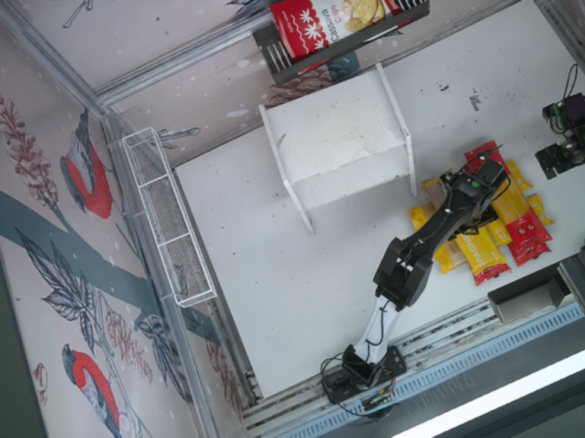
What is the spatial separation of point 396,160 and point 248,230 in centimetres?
45.3

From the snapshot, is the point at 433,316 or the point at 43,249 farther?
the point at 433,316

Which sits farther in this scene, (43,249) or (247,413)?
(247,413)

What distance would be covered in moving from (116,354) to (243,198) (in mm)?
841

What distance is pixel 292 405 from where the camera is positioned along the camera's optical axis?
1747mm

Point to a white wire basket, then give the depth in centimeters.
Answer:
(196, 246), 156.9 centimeters

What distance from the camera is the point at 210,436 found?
54.56 inches

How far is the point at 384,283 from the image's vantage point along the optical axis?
1445mm

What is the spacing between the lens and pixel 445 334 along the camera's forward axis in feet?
5.666

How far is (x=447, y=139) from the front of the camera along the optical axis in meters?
1.894

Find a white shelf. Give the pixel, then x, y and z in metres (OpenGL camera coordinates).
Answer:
(322,133), at (0.067, 0.192, -1.601)

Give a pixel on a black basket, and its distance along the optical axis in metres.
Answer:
(289,74), 1.656 metres

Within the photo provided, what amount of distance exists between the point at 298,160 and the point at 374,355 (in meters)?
0.460

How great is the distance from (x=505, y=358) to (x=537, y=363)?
0.237 feet

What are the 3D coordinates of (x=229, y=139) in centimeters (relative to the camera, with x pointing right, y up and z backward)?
(-18.1, 22.9, -206.2)

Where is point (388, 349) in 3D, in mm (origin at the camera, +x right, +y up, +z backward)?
(232, -315, -1725)

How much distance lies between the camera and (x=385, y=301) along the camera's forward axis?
147.0 centimetres

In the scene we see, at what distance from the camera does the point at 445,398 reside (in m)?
1.686

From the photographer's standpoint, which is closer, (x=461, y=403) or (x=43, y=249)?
(x=43, y=249)

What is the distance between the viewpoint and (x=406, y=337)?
5.733 feet
